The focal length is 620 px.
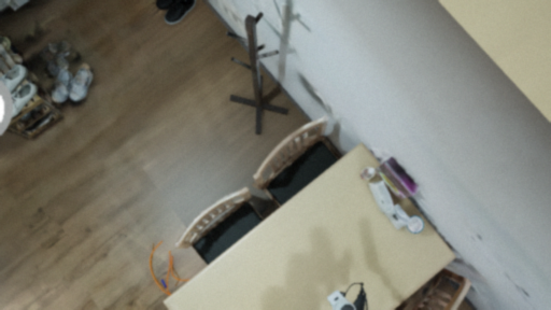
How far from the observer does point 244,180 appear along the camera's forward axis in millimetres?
3987

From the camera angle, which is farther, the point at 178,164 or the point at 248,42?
the point at 178,164

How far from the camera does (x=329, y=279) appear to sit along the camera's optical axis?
315.8 centimetres

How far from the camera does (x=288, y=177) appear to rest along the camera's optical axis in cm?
352.3

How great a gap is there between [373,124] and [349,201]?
53.9 cm

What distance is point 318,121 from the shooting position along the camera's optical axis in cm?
316.3

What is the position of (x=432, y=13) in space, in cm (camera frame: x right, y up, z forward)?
(41.1, 37.1, 163.7)

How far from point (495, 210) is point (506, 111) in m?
0.723

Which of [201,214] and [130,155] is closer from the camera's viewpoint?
[201,214]

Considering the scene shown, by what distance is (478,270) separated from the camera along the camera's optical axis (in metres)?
3.131

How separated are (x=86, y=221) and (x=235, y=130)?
43.20 inches

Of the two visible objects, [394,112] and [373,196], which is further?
[373,196]

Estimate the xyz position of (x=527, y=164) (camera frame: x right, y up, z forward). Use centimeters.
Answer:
(72.6, -2.6, 179.5)

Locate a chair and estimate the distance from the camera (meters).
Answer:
(312, 153), 3.543 meters

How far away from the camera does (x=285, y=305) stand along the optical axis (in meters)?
3.137

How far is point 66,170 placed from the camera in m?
3.976

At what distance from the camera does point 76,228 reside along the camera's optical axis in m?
3.928

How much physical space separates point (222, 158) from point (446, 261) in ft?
5.094
